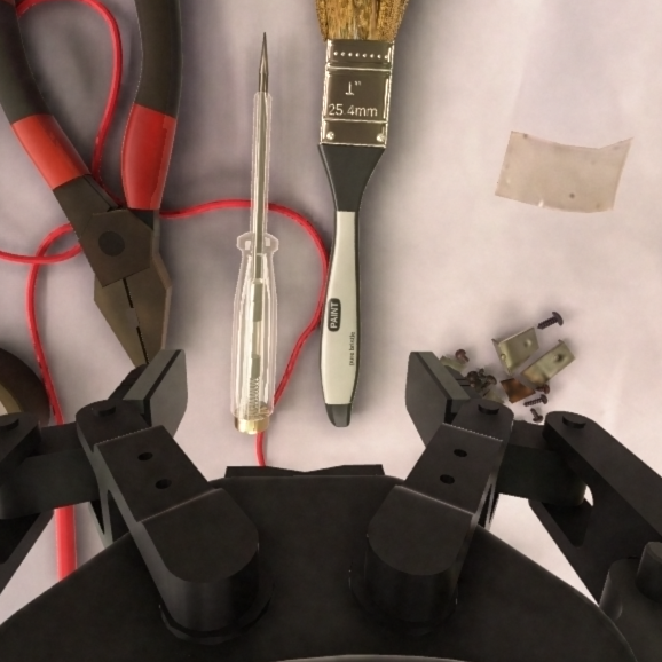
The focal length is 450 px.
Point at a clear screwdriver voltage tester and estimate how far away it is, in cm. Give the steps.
Position in the image: (247, 338)
Opposite edges: (250, 433), (266, 37)
Size in pixels = sqrt((266 - 250)**2 + (433 - 37)**2) = 396 px
Real size ~ 15.9 cm
Distance from the camera = focal length * real size / size in pixels = 450 * 15.9 / 396 = 18.1 cm
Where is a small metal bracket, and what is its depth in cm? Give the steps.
Position in the image: (560, 354)
Opposite edges: (531, 380), (568, 348)
Size in pixels = sqrt((568 - 531)**2 + (380 - 348)**2) = 49 px
Real size ~ 2.3 cm
Distance from the camera = focal length * real size / size in pixels = 450 * 2.3 / 49 = 21.1 cm
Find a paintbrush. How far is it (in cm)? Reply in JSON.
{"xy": [370, 2], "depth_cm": 15.9}
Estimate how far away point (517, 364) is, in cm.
21.2
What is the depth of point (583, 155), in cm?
19.1
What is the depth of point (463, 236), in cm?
19.9
